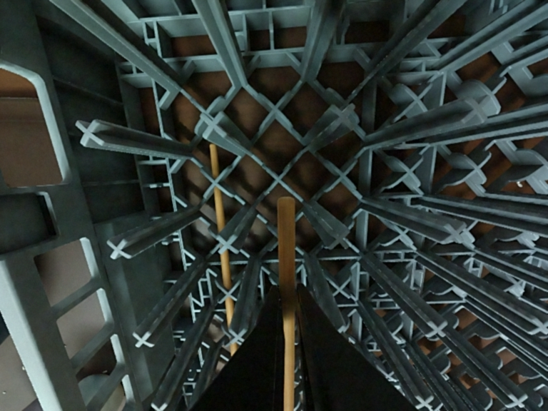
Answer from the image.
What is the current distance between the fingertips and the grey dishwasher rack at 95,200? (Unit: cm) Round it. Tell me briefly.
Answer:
Roughly 15 centimetres.
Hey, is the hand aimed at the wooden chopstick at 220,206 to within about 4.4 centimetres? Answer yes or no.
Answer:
No
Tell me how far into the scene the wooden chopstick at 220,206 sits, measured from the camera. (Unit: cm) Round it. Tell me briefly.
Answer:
Roughly 15 centimetres.
